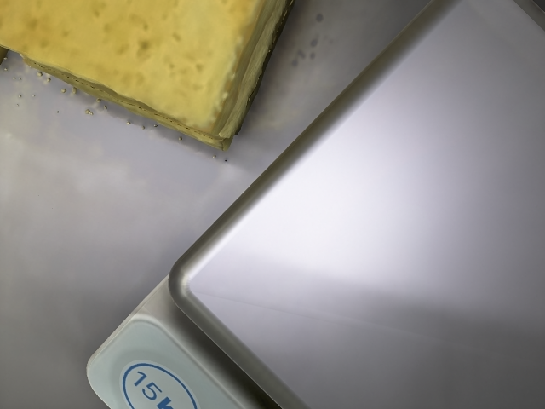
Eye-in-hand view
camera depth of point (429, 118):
271mm
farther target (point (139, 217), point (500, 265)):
point (139, 217)
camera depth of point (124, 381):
326mm
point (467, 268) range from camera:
270mm
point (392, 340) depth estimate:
269mm
